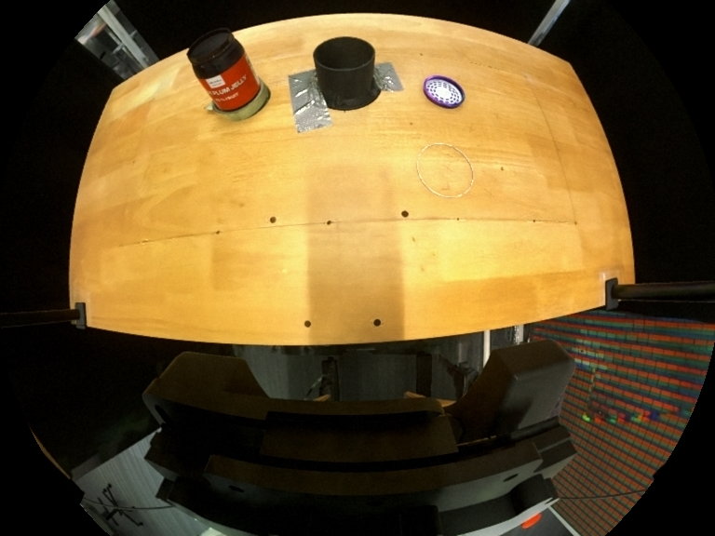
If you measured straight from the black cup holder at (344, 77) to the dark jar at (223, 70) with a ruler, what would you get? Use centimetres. 14.8
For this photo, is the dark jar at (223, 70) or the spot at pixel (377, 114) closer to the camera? dark jar at (223, 70)
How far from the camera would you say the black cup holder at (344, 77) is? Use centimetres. 24.8
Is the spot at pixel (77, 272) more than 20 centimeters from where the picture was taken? Yes
